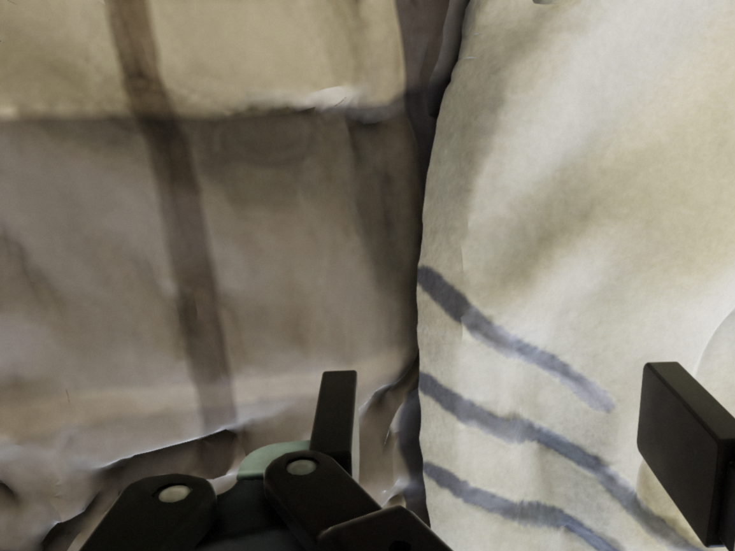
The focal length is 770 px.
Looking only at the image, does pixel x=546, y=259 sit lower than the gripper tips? No
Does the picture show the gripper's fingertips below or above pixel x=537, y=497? Above
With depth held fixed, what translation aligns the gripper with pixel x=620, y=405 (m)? 0.046 meters to the right, 0.026 meters down
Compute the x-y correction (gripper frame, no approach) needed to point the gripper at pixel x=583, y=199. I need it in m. 0.030 meters to the right, 0.036 meters up
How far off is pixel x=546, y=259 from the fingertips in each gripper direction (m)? 0.020 meters to the right, 0.021 meters up, 0.040 meters forward
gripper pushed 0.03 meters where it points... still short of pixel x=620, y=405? Yes
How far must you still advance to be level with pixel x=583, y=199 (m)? 0.046 meters
